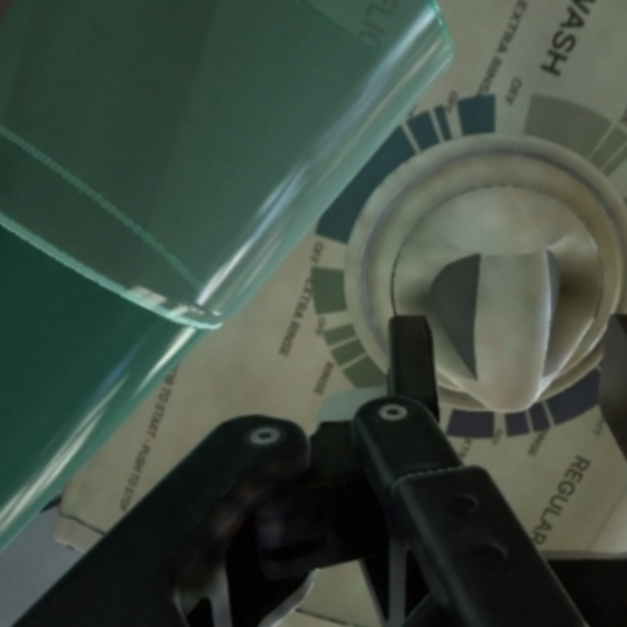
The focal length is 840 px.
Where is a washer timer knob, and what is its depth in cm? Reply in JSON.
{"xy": [515, 221], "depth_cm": 18.3}
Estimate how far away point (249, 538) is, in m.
0.117
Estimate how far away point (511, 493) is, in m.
0.243
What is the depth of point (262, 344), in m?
0.221
